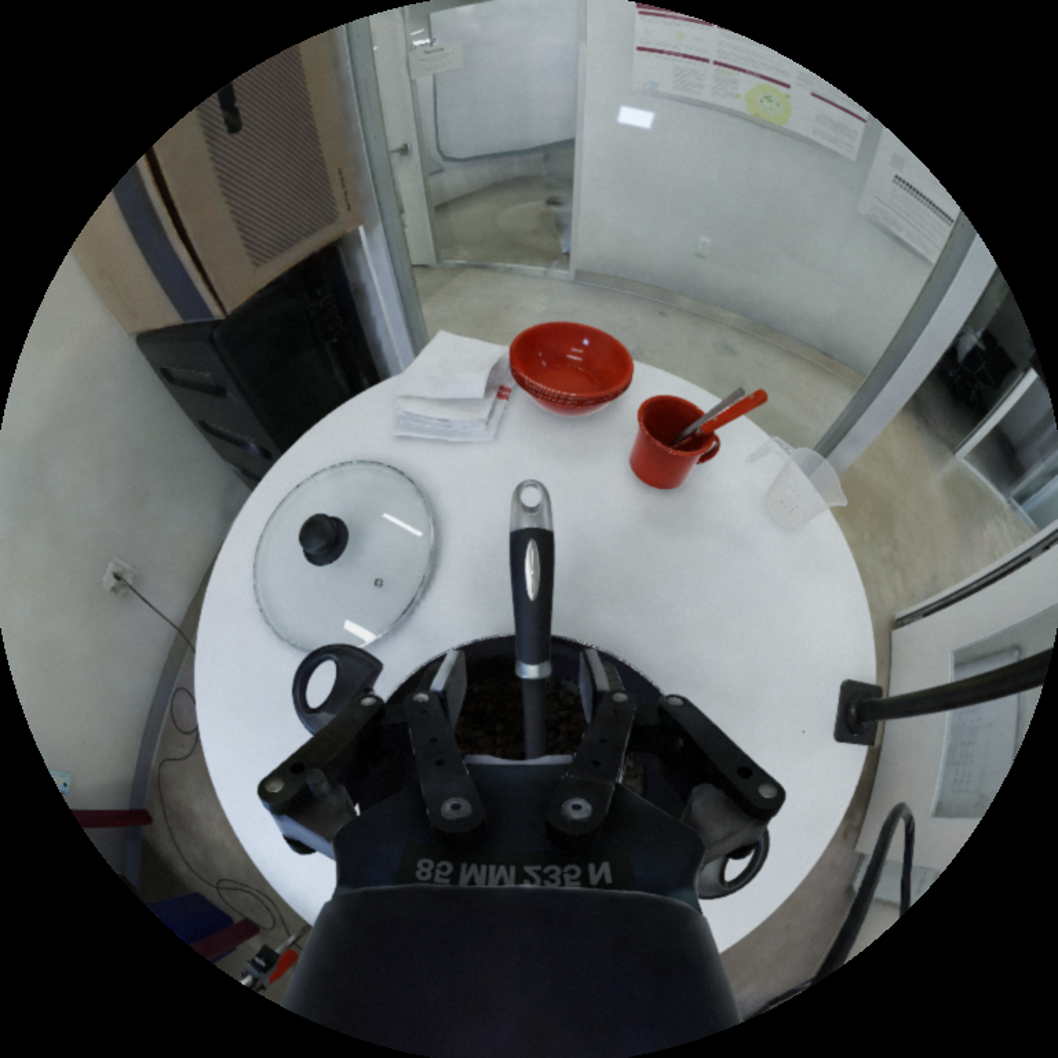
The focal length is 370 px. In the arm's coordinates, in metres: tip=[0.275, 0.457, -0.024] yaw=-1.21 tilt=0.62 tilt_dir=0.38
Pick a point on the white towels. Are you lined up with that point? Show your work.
White towels: pixel (469, 371)
Going straight down, the gripper lands at: (525, 675)
Offset right in the picture ~ -0.079 m
Offset up in the picture ~ 0.376 m
Picture right, in the arm's axes = (cos(yaw), sin(yaw)) = (cos(-1.21), sin(-1.21)) = (0.353, -0.936)
Picture up, in the arm's axes = (-sin(yaw), cos(yaw)) = (0.936, 0.353)
Move = offset right * picture right + offset up * picture up = -0.079 * (0.353, -0.936) + 0.376 * (0.936, 0.353) = (0.324, 0.207) m
Target = tip + move = (0.275, 0.457) + (0.324, 0.207) = (0.599, 0.664) m
Distance to move = sqrt(0.324**2 + 0.207**2) = 0.384 m
Lined up (within 0.02 m)? 0.384 >= 0.02, so no
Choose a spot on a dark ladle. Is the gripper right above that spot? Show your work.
Dark ladle: pixel (533, 606)
Going straight down, the gripper lands at: (525, 675)
Offset right in the picture ~ 0.006 m
Offset up in the picture ~ 0.042 m
Picture right, in the arm's axes = (cos(yaw), sin(yaw)) = (cos(-1.21), sin(-1.21)) = (0.353, -0.936)
Picture up, in the arm's axes = (-sin(yaw), cos(yaw)) = (0.936, 0.353)
Move = offset right * picture right + offset up * picture up = 0.006 * (0.353, -0.936) + 0.042 * (0.936, 0.353) = (0.041, 0.009) m
Target = tip + move = (0.275, 0.457) + (0.041, 0.009) = (0.316, 0.466) m
Distance to move = sqrt(0.041**2 + 0.009**2) = 0.042 m
Lined up (within 0.02 m)? 0.042 >= 0.02, so no
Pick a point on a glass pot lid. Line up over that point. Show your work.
Glass pot lid: pixel (329, 531)
Going straight down, the gripper lands at: (525, 675)
Offset right in the picture ~ -0.204 m
Offset up in the picture ~ 0.136 m
Picture right, in the arm's axes = (cos(yaw), sin(yaw)) = (cos(-1.21), sin(-1.21)) = (0.353, -0.936)
Picture up, in the arm's axes = (-sin(yaw), cos(yaw)) = (0.936, 0.353)
Move = offset right * picture right + offset up * picture up = -0.204 * (0.353, -0.936) + 0.136 * (0.936, 0.353) = (0.055, 0.239) m
Target = tip + move = (0.275, 0.457) + (0.055, 0.239) = (0.330, 0.696) m
Distance to move = sqrt(0.055**2 + 0.239**2) = 0.245 m
Lined up before moving (within 0.02 m)? 0.245 >= 0.02, so no
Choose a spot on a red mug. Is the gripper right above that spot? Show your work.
Red mug: pixel (667, 470)
Going straight down, the gripper lands at: (525, 675)
Offset right in the picture ~ 0.155 m
Offset up in the picture ~ 0.217 m
Picture right, in the arm's axes = (cos(yaw), sin(yaw)) = (cos(-1.21), sin(-1.21)) = (0.353, -0.936)
Picture up, in the arm's axes = (-sin(yaw), cos(yaw)) = (0.936, 0.353)
Move = offset right * picture right + offset up * picture up = 0.155 * (0.353, -0.936) + 0.217 * (0.936, 0.353) = (0.258, -0.068) m
Target = tip + move = (0.275, 0.457) + (0.258, -0.068) = (0.533, 0.389) m
Distance to move = sqrt(0.258**2 + (-0.068)**2) = 0.267 m
Lined up (within 0.02 m)? 0.267 >= 0.02, so no
